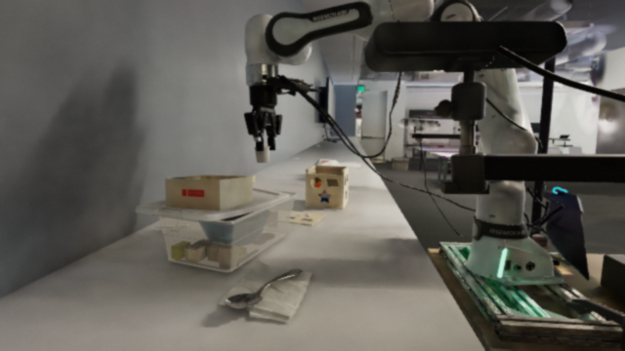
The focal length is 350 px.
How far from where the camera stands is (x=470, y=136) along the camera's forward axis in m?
0.31

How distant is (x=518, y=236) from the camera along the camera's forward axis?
86.0cm

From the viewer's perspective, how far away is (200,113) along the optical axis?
4.361 feet

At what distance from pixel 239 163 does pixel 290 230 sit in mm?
925

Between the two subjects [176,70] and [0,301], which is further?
[176,70]

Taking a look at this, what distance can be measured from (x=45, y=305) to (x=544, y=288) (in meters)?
1.10

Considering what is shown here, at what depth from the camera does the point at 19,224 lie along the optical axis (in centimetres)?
60.8

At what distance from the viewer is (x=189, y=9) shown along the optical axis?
1212 millimetres

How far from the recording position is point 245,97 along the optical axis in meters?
1.89

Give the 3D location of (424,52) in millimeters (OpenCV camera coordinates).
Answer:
(89, -99, 277)

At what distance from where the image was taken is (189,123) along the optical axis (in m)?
1.24

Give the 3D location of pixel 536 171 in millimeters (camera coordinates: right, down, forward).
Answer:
(191, -4, 296)

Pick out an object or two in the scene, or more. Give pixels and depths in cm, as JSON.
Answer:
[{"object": "clear plastic bin", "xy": [225, 256], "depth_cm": 68.5}, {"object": "cube shaped wooden shape sorter", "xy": [335, 181], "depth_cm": 137.3}, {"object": "wooden sorter lid board", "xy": [311, 216], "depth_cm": 112.3}, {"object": "open wooden box", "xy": [205, 192], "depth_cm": 68.5}]

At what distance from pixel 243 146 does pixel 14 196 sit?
4.293 ft

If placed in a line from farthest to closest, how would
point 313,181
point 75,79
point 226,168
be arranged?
point 226,168, point 313,181, point 75,79

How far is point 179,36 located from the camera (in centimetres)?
114.4

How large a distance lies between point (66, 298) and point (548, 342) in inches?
35.33

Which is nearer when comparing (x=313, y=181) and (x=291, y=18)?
(x=291, y=18)
